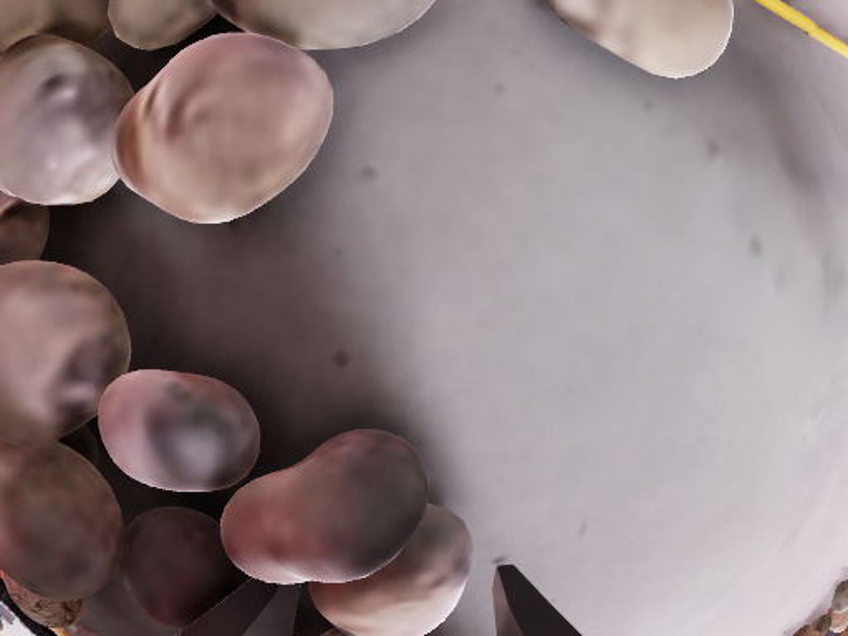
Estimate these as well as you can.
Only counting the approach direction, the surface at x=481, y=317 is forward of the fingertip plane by 1.1 cm.
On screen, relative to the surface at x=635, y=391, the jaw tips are lower.
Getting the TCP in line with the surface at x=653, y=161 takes 5.7 cm to the right and 9.6 cm up.
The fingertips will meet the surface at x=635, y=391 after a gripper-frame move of 5.7 cm to the right, 4.4 cm up and 1.2 cm forward.
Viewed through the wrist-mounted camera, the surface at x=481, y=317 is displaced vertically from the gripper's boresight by 6.1 cm up.
